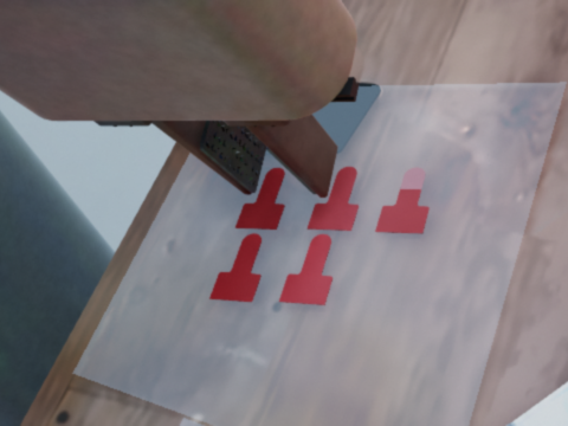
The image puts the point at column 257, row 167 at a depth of 0.484 m.
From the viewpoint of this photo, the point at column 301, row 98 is 0.351 m away.
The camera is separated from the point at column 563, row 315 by 0.408 m.
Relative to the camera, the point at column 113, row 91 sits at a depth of 0.372 m.
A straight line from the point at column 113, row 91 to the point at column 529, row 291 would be 0.184 m long.
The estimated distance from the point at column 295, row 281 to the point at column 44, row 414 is 0.130 m.
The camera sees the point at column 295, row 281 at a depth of 0.460 m.
